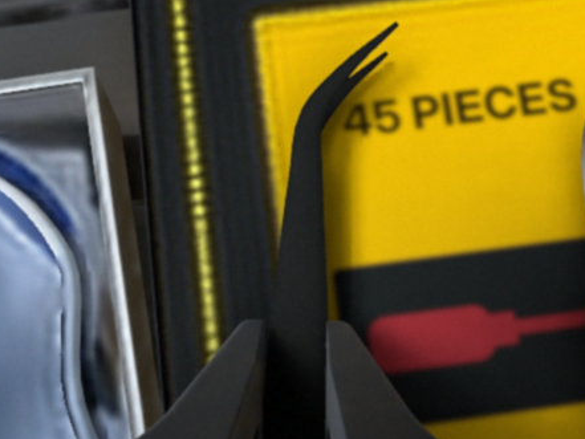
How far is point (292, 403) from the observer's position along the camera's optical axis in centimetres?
11.0

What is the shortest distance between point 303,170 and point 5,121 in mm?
65

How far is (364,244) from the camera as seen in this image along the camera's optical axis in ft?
0.42

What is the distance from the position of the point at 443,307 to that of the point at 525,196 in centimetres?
2.3

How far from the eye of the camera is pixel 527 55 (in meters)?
0.13

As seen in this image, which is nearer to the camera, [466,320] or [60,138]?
[466,320]

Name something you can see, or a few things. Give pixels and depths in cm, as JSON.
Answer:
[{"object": "black tweezers", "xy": [285, 361], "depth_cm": 11.1}]

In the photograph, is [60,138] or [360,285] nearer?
[360,285]

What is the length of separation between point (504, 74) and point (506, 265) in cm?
3.2

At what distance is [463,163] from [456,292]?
0.069 feet

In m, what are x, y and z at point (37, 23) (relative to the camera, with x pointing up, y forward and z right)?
(0.043, 0.178, -0.056)

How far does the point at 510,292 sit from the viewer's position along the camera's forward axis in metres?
0.12

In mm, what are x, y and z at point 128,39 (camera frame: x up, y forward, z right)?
(40, 177, -36)

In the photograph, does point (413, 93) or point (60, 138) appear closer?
point (413, 93)

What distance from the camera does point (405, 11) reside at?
0.440ft

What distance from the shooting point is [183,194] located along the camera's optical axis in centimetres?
12.9

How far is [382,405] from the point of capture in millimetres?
82

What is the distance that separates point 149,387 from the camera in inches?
5.53
